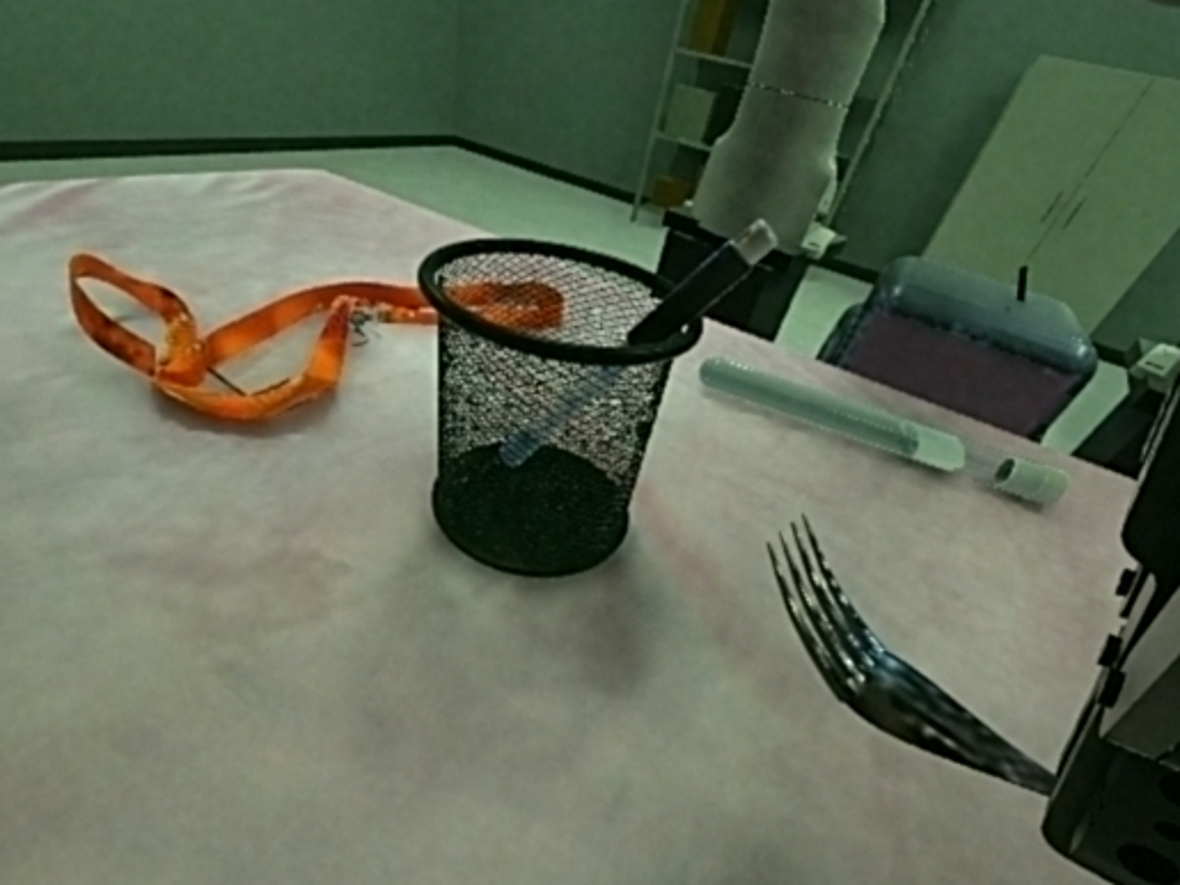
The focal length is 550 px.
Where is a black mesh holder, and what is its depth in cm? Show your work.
Location: (518, 555)
Endpoints: (560, 243), (560, 577)
Size in the image = 577 − 243 = 334 px
Physical size ≈ 12.7 cm
Depth = focal length × physical size ÷ size in the image = 550 × 12.7 ÷ 334 = 20.9 cm
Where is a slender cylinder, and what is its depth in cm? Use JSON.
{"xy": [915, 439], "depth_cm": 31.8}
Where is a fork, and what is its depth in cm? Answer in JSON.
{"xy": [913, 698], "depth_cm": 11.8}
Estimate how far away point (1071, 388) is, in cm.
50.2
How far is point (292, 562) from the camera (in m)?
0.192
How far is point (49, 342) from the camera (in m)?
0.266
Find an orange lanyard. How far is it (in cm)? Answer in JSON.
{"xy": [262, 351], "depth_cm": 29.2}
